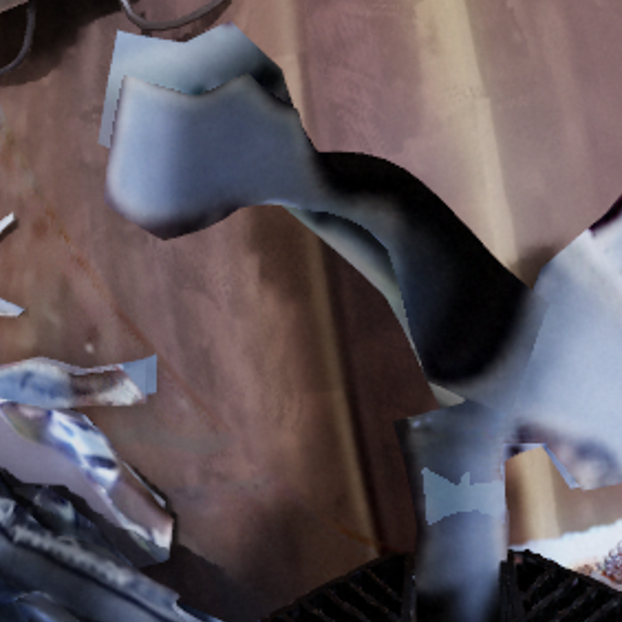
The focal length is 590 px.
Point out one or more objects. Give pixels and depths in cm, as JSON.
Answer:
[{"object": "narrow denim offcut", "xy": [49, 389], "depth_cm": 21.0}, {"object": "denim scrap", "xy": [215, 95], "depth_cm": 7.4}]

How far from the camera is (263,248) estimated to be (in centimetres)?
19.6

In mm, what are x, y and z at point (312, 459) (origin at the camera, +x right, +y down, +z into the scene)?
(-1, 51, 197)

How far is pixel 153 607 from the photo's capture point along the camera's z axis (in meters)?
0.168

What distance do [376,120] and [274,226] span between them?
4.9 cm

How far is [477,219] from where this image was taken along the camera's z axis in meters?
0.181

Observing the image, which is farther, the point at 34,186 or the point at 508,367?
the point at 34,186

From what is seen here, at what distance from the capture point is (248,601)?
0.206 meters

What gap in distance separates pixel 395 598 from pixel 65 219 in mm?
186

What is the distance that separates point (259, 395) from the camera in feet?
0.654

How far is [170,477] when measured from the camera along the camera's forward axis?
0.208 m

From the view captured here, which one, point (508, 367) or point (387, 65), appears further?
point (387, 65)

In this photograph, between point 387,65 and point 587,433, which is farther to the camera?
point 387,65

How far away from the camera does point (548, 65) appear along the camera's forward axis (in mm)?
173

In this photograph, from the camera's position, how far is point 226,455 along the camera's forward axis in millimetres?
203

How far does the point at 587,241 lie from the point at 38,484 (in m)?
0.214

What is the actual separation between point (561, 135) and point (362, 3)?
0.275 feet

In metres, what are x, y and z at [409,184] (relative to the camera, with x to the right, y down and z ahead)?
(0.011, -0.014, 0.065)
